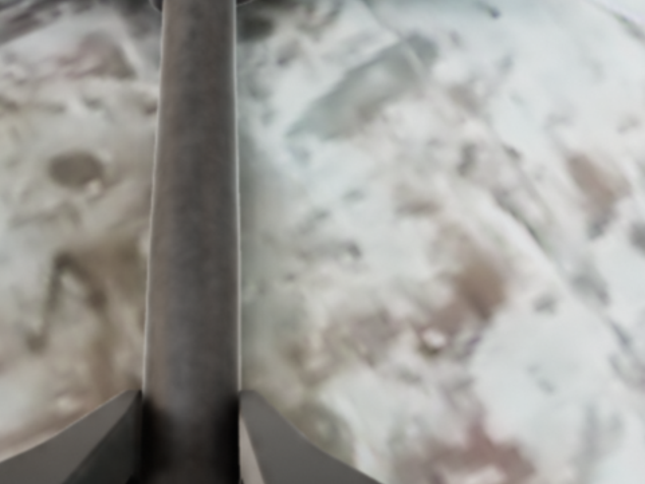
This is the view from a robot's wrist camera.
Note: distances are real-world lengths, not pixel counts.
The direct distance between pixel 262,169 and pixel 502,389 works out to 2.5in.
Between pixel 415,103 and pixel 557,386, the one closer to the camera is pixel 557,386.
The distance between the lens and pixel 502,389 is 5.3in.
